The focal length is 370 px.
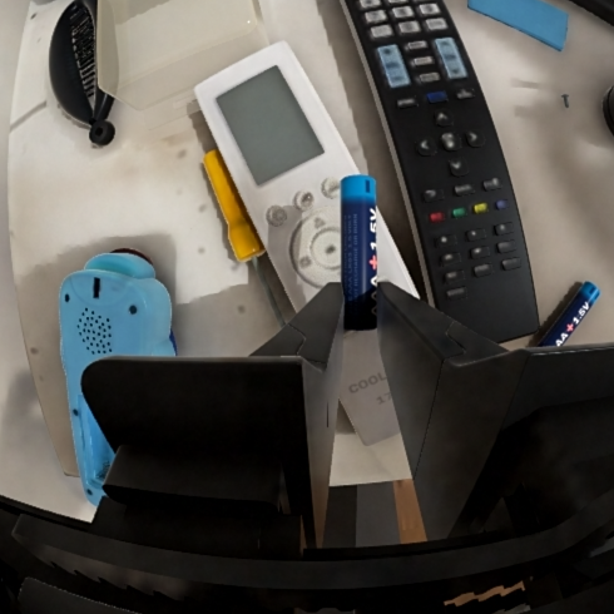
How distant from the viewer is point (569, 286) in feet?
0.524

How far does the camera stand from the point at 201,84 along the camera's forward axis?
6.05 inches

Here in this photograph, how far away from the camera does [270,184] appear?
0.512 ft

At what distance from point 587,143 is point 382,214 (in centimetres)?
12.4

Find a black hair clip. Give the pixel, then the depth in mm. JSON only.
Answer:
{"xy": [77, 19], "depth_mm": 167}

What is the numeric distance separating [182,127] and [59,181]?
9.2 centimetres

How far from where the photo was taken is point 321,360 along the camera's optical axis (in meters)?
0.062

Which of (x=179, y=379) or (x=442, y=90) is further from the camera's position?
(x=442, y=90)

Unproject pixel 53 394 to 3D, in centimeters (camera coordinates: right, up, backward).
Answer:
(-17.5, -5.9, -21.2)

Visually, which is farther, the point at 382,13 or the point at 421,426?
the point at 382,13

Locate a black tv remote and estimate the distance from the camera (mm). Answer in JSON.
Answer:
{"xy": [416, 60], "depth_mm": 136}

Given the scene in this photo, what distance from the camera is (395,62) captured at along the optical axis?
138mm

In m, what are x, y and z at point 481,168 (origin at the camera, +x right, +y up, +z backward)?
(0.074, 0.060, -0.141)

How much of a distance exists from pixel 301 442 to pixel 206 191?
0.535ft

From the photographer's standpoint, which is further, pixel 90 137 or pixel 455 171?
pixel 90 137

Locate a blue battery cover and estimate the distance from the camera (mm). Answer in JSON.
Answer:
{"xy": [514, 11], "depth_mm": 140}

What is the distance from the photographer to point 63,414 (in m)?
0.213

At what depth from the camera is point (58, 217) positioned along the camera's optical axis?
194 millimetres

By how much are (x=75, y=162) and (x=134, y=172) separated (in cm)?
4.9

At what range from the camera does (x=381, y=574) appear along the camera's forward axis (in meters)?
0.028
